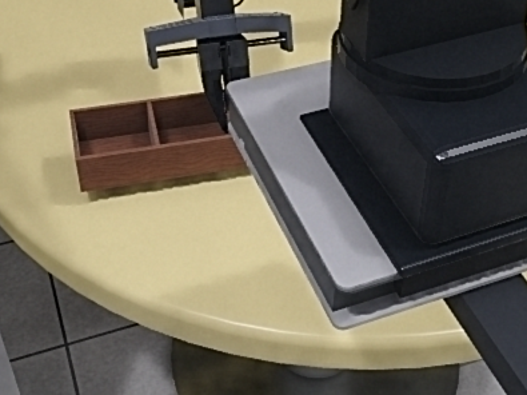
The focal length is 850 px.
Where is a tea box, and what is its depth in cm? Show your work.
Pixel: (102, 144)
Opposite edges: (151, 98), (163, 180)
Apparent size = sqrt((163 - 151)^2 + (180 - 98)^2) = 83 px
Physical size ≈ 8.5 cm
Distance = focal length * physical size / apparent size = 850 * 8.5 / 83 = 87.0 cm
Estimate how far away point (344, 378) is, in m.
1.543
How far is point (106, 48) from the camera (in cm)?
109.4
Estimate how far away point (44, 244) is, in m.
0.846
